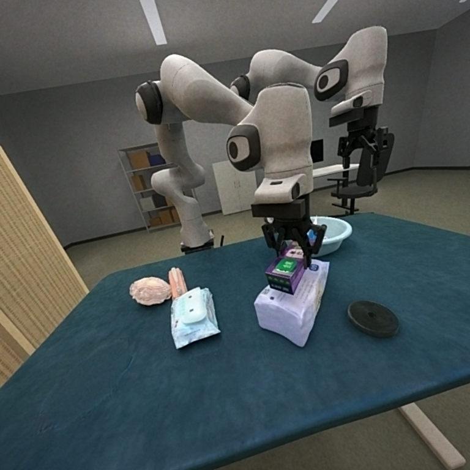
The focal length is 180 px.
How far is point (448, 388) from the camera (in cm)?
28.4
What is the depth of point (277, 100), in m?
0.271
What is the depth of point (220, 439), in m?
0.265
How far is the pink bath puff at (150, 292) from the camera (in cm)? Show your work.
Physical size ≈ 8.5 cm
Edge pixels: (149, 277), (152, 304)
Size in pixels = sqrt((152 - 149)^2 + (304 - 277)^2) = 27 px
Depth = focal length * physical size / size in pixels = 180 * 8.5 / 27 = 56.7 cm
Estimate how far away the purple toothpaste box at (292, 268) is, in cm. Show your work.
Physical size ≈ 7.0 cm
Edge pixels: (274, 260), (303, 274)
Size in pixels = sqrt((303 - 274)^2 + (274 - 260)^2) = 32 px
Depth = focal length * physical size / size in pixels = 180 * 7.0 / 32 = 39.4 cm
